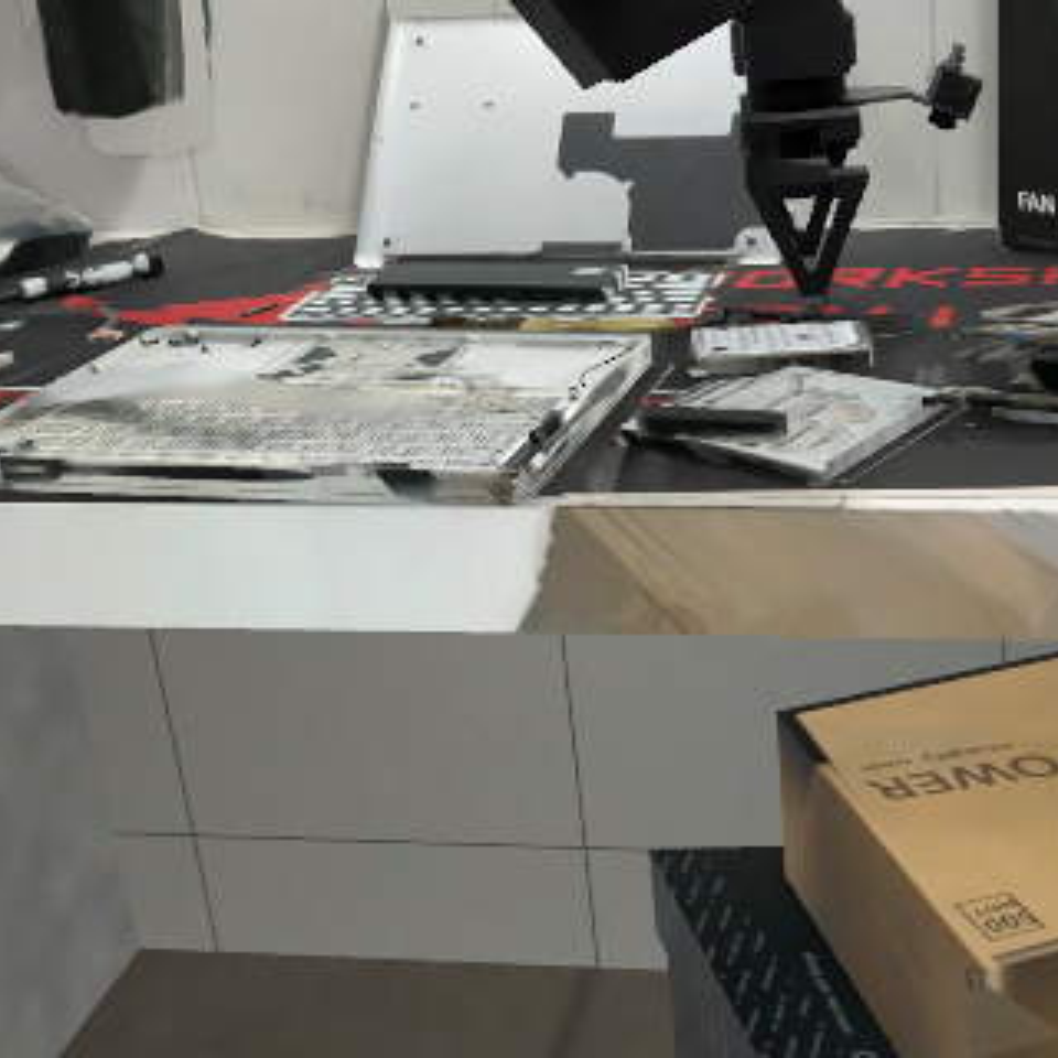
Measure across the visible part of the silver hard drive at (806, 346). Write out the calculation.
Physical size: about 10.8 cm
Opposite edges: (691, 352), (872, 343)
Size in the image = sqrt((872 - 691)^2 + (352 - 343)^2) = 181 px
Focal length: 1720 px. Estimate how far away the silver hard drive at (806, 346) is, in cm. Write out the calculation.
Depth = focal length * physical size / size in the image = 1720 * 10.8 / 181 = 102.6 cm
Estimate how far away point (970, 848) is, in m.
0.808
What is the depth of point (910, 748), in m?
0.894
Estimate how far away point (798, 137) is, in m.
1.044
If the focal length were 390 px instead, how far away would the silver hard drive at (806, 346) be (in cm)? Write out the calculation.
Depth = focal length * physical size / size in the image = 390 * 10.8 / 181 = 23.3 cm
